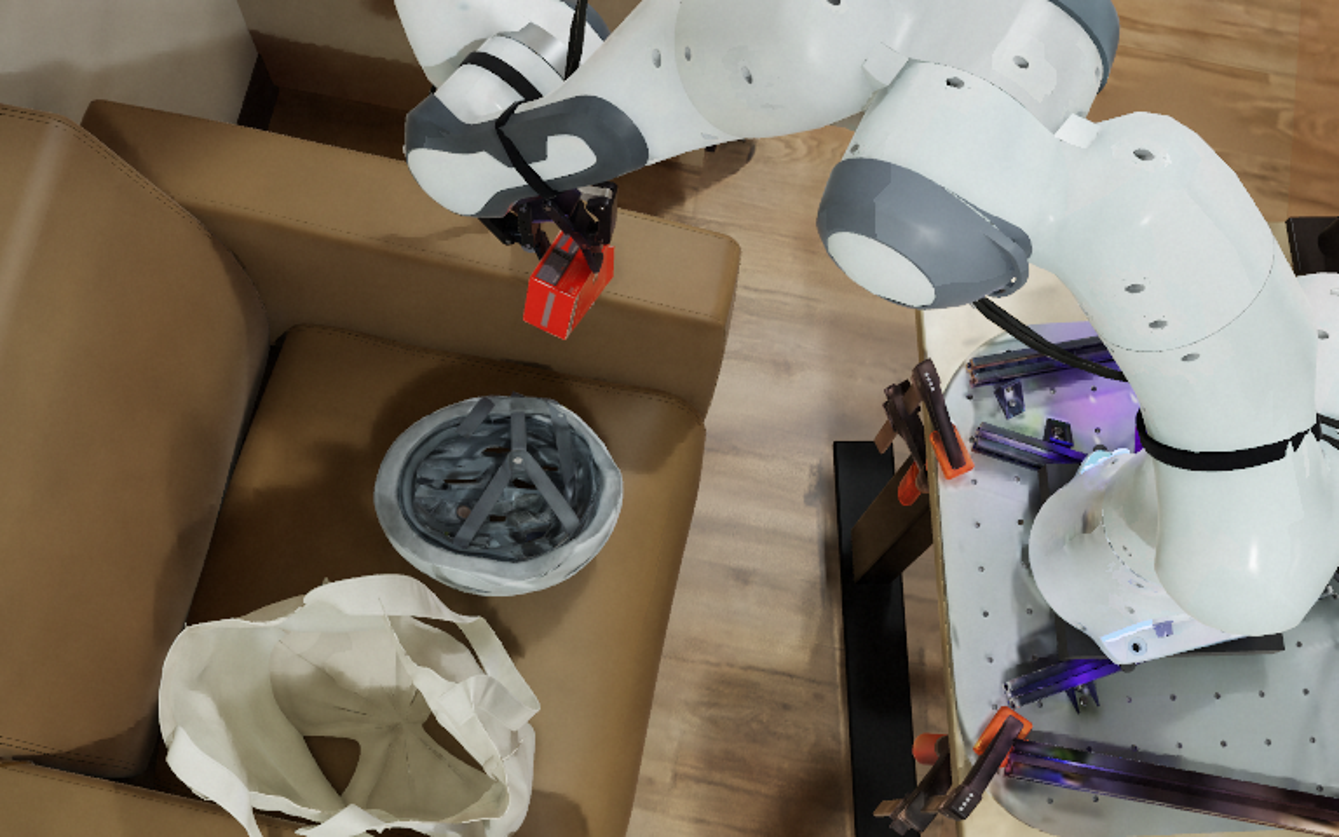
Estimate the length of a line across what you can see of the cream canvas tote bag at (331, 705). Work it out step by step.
Physical span ≈ 36.1 cm
Endpoints: (159, 705), (540, 705)
Apparent span = 540 − 159 = 381 px
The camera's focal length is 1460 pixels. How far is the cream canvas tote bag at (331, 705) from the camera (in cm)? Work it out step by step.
Distance = focal length × physical span ÷ apparent span = 1460 × 36.1 ÷ 381 = 138.3 cm
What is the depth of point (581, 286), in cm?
132.3
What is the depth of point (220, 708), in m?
1.348
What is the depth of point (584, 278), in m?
1.338
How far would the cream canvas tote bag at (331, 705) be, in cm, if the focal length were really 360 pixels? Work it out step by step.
Distance = focal length × physical span ÷ apparent span = 360 × 36.1 ÷ 381 = 34.1 cm
